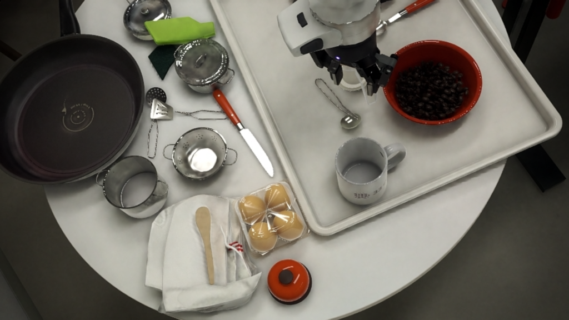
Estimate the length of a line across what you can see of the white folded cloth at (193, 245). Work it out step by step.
Real size ≈ 19.5 cm
Edge pixels: (181, 201), (212, 311)
Size in the image = √((212 − 181)² + (311 − 201)²) = 114 px
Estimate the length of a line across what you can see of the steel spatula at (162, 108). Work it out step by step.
Real size ≈ 4.2 cm
Edge pixels: (151, 108), (173, 108)
Size in the image = 173 − 151 = 22 px
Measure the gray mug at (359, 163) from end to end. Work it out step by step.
Real size ≈ 9.0 cm
Edge pixels: (337, 150), (386, 179)
Size in the image = √((386 − 337)² + (179 − 150)²) = 57 px
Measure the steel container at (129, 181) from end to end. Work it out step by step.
Real size ≈ 11.0 cm
Edge pixels: (118, 160), (151, 215)
Size in the image = √((151 − 118)² + (215 − 160)²) = 64 px
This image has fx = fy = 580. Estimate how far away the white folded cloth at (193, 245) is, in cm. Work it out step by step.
Depth = focal length × real size / size in the image = 580 × 19.5 / 114 = 99.2 cm
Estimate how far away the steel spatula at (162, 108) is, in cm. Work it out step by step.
Depth = focal length × real size / size in the image = 580 × 4.2 / 22 = 110.7 cm
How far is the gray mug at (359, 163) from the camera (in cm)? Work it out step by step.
Depth = focal length × real size / size in the image = 580 × 9.0 / 57 = 91.6 cm
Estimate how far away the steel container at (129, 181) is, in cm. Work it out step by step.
Depth = focal length × real size / size in the image = 580 × 11.0 / 64 = 99.7 cm
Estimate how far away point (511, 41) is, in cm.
122.9
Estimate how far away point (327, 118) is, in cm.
103.2
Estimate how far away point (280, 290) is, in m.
0.894
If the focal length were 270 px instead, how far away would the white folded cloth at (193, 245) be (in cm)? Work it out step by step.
Depth = focal length × real size / size in the image = 270 × 19.5 / 114 = 46.2 cm
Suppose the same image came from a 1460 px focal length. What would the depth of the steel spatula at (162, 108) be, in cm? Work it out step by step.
Depth = focal length × real size / size in the image = 1460 × 4.2 / 22 = 278.7 cm
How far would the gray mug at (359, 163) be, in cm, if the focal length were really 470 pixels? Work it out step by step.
Depth = focal length × real size / size in the image = 470 × 9.0 / 57 = 74.2 cm
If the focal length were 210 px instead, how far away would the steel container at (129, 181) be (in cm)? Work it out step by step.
Depth = focal length × real size / size in the image = 210 × 11.0 / 64 = 36.1 cm
